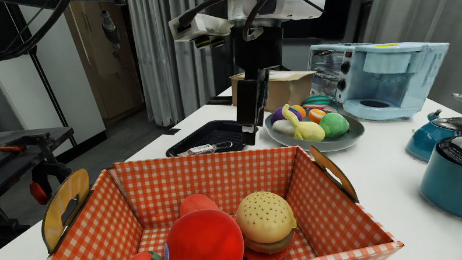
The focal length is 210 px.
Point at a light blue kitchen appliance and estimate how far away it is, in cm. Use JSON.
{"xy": [403, 90], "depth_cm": 61.8}
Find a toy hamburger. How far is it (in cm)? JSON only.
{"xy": [264, 220], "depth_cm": 21.5}
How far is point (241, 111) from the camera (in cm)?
28.7
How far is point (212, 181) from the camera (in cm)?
29.1
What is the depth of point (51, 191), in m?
0.594
